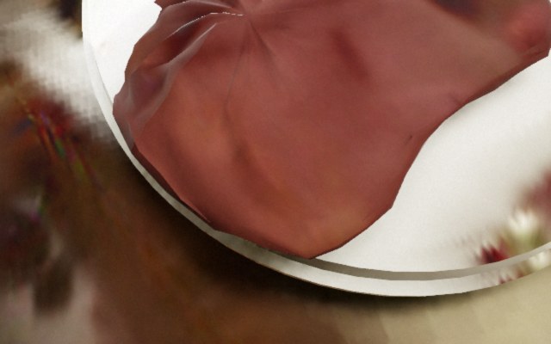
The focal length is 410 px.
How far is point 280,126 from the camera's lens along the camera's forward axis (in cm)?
14.8

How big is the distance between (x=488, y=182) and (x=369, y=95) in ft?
0.215

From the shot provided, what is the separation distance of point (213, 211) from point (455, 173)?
100mm

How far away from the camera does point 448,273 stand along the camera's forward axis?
0.169m

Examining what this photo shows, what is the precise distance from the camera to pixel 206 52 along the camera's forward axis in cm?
16.7

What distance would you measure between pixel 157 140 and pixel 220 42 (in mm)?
48

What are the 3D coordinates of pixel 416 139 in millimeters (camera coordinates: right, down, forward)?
(50, -12, 145)

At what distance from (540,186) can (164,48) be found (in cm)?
17.3

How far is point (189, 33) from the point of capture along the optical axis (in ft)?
0.583

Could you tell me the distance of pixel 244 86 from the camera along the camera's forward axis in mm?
157

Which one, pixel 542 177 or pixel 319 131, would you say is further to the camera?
pixel 542 177

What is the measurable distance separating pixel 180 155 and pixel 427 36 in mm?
106

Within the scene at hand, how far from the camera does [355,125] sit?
14.6 centimetres

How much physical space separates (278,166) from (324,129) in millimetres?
22

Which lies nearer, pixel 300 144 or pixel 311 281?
pixel 300 144

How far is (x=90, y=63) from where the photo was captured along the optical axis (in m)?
0.223

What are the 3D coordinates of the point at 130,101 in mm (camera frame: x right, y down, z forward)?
(-66, -32, 185)

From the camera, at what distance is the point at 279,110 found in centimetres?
15.0

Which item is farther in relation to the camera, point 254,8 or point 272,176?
point 254,8

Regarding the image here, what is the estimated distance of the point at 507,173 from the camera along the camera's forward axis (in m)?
0.169

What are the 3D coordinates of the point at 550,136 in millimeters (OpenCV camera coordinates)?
(117, -15, 172)
